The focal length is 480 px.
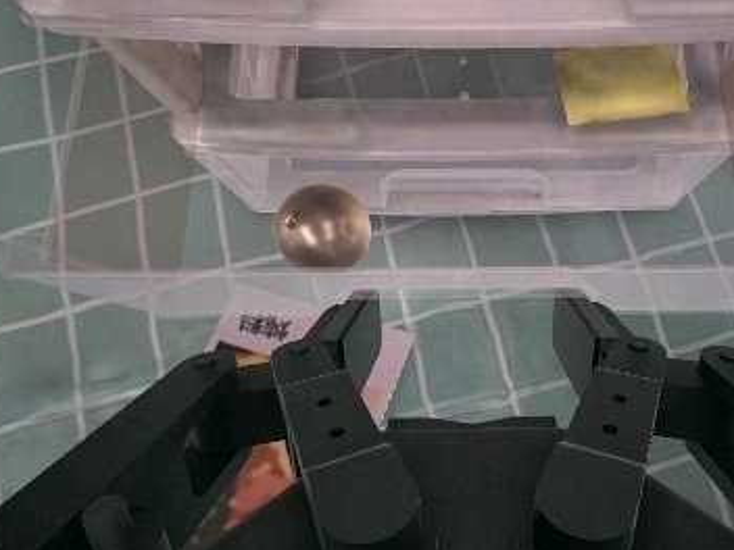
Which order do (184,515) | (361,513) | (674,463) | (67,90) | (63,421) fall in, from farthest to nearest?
1. (67,90)
2. (63,421)
3. (674,463)
4. (184,515)
5. (361,513)

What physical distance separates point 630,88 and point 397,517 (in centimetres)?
15.9

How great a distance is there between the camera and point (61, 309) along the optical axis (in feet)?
0.884

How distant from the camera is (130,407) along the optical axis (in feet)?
0.332

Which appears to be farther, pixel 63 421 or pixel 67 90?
pixel 67 90

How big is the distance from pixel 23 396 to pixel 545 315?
0.801 feet

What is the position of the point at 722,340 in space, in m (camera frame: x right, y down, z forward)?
(0.171, 0.031, 0.195)

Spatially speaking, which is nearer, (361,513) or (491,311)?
(361,513)

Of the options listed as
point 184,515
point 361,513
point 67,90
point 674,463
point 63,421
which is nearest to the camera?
point 361,513

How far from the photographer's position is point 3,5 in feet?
1.039

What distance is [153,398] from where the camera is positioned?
0.103m

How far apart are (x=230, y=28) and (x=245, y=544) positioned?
11.1 cm

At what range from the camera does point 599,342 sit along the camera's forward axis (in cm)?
10.7

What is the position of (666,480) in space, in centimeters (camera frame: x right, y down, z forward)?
(13.8, 9.3, 19.1)

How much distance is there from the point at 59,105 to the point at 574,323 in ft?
0.957

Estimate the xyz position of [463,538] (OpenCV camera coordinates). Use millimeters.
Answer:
(14, 35, 62)

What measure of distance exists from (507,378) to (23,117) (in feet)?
0.933

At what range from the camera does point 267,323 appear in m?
0.243

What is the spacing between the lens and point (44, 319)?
270mm

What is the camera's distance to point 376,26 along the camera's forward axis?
0.379 ft

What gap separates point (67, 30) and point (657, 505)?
0.165 m

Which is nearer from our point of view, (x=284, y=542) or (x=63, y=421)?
(x=284, y=542)

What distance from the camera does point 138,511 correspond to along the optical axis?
0.292 ft
